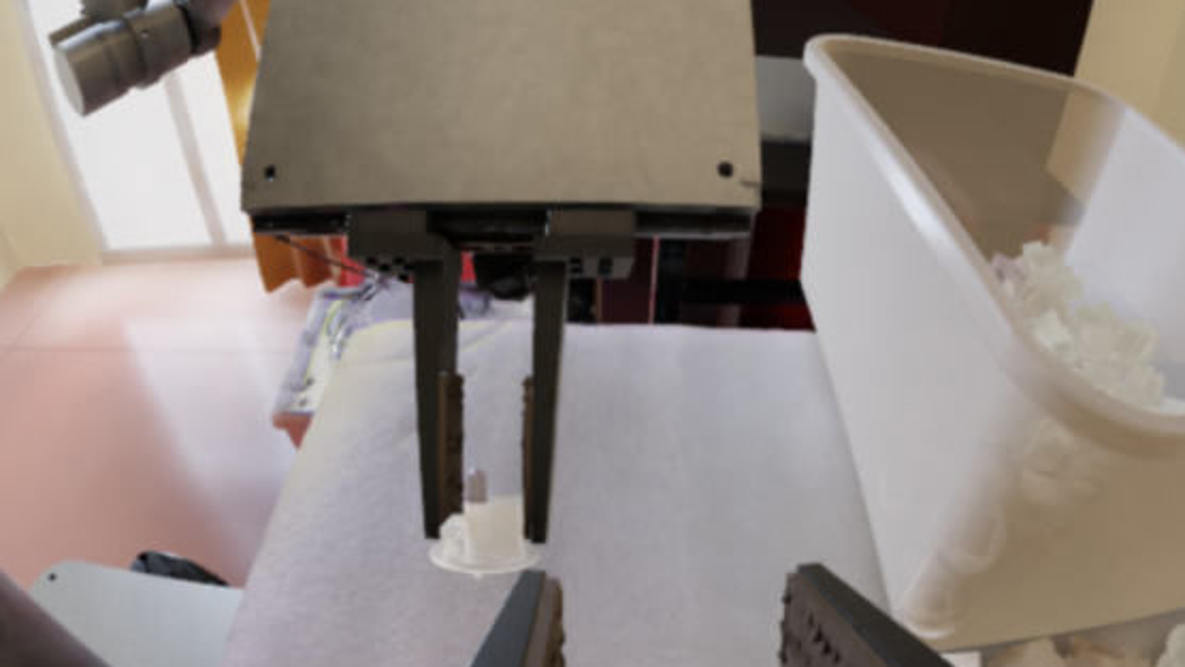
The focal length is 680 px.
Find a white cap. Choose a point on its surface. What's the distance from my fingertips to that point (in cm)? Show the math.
Where the fingertips would meet: at (673, 644), depth ≈ 10.4 cm
White cap: at (504, 546), depth ≈ 17.0 cm
Ahead = object depth - fingertip depth = 17.0 - 10.4 = 6.6 cm
Right of the fingertips ≈ -3.7 cm
Down from the fingertips ≈ 0.4 cm
Distance = √(ahead² + right² + down²) = √(6.6² + (-3.7)² + 0.4²) = 7.6 cm
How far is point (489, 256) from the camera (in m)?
0.224
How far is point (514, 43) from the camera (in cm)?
18.0
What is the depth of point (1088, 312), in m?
0.303
